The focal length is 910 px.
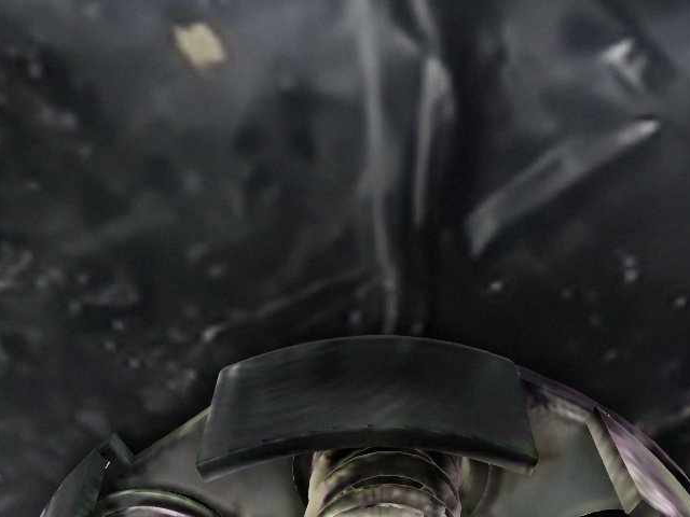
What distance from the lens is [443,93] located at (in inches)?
4.02

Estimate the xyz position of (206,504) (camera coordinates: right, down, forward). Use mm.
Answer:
(-19, 33, 124)

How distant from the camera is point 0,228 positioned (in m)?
0.110

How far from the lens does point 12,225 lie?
11.0cm

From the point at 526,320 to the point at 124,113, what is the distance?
0.178 ft

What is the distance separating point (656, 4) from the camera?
98 mm

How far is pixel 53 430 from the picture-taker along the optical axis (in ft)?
0.397

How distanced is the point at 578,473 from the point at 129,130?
71mm

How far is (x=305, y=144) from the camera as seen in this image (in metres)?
0.105

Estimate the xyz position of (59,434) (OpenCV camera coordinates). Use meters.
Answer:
(-0.038, 0.023, 0.121)

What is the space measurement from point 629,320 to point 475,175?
2.8cm

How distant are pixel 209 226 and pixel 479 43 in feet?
0.124

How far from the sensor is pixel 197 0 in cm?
9.9

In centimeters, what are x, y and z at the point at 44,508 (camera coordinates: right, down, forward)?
(-4.1, 3.4, 12.4)

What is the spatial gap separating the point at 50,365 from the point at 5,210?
0.84 inches

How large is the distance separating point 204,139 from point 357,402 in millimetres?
35

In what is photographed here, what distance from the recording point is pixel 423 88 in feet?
0.334

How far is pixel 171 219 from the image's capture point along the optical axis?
0.109 metres
